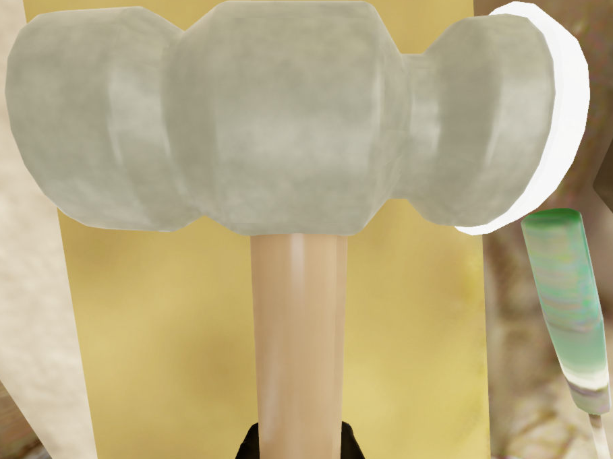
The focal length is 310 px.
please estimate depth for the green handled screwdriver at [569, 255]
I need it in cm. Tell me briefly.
Maybe 11 cm.
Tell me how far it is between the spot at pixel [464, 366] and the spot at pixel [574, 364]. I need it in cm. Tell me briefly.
Roughly 6 cm.
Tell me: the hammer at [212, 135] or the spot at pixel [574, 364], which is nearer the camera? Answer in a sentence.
It looks like the hammer at [212, 135] is nearer.
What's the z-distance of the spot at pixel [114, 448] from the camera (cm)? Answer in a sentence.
I'd estimate 11 cm.
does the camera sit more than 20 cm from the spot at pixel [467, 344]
No.
